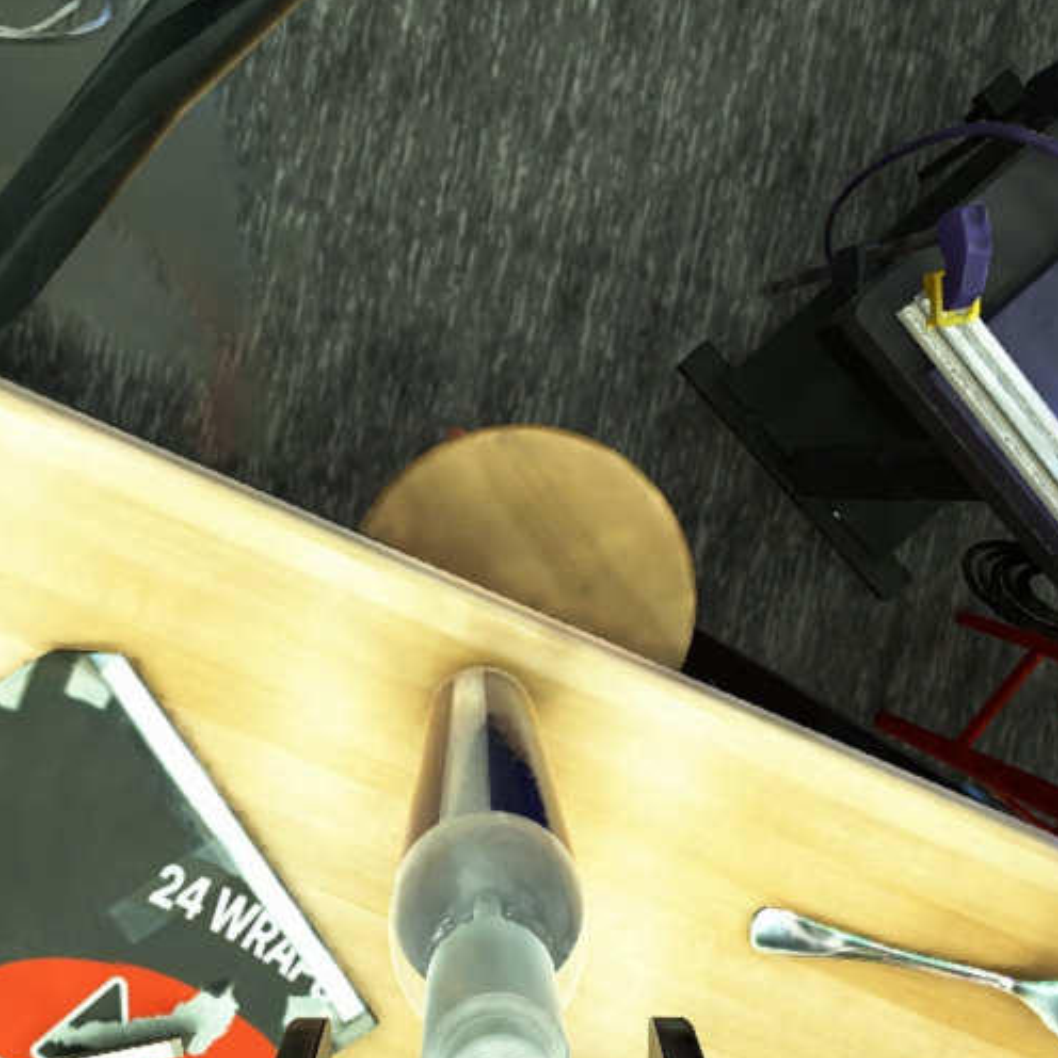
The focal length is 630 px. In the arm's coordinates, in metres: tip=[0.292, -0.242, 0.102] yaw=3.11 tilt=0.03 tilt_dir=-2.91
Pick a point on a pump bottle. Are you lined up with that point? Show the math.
Pump bottle: pixel (502, 852)
Where the gripper would land: (488, 1014)
Offset right in the image ~ 0.003 m
Offset up in the image ~ 0.019 m
Image right, in the arm's axes = (cos(yaw), sin(yaw)) = (cos(3.11), sin(3.11)) = (-1.000, 0.032)
Image up, in the arm's axes = (-sin(yaw), cos(yaw)) = (-0.032, -1.000)
Move = offset right * image right + offset up * image up = 0.003 * (-1.000, 0.032) + 0.019 * (-0.032, -1.000) = (-0.004, -0.019) m
Goal = tip + move = (0.292, -0.242) + (-0.004, -0.019) = (0.288, -0.261) m
Length of the move = sqrt((-0.004)**2 + (-0.019)**2) = 0.019 m
Lined up (within 0.02 m)? 0.019 < 0.02, so yes
